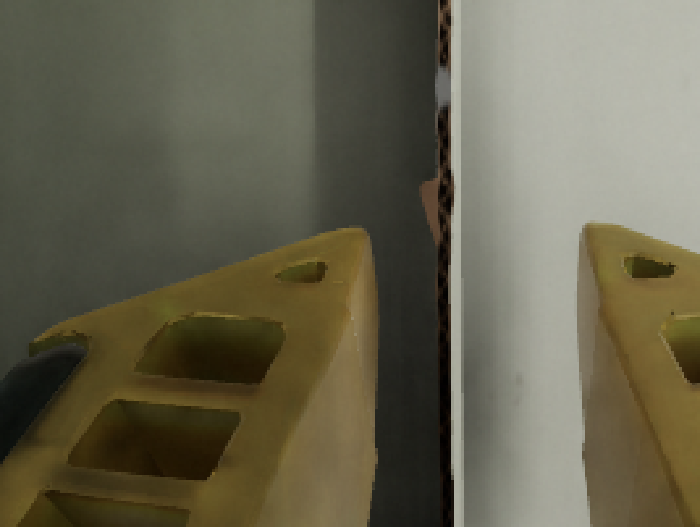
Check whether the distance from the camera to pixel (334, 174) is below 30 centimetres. Yes
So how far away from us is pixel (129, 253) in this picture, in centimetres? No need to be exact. I'd estimate 14 centimetres.
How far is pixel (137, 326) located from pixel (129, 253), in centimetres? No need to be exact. About 7 centimetres, straight-line.
